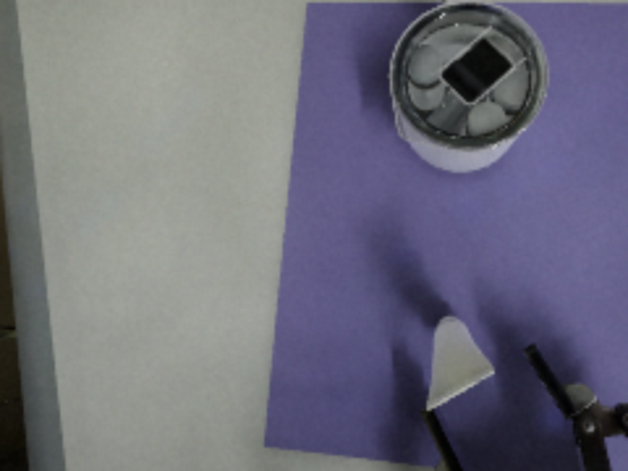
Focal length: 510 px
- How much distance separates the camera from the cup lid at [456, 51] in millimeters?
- 268 millimeters
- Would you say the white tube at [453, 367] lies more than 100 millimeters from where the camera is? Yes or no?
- yes
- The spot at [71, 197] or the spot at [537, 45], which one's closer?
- the spot at [537, 45]
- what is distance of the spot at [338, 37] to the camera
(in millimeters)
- 377 millimeters
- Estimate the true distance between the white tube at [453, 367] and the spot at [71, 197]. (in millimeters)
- 330 millimeters
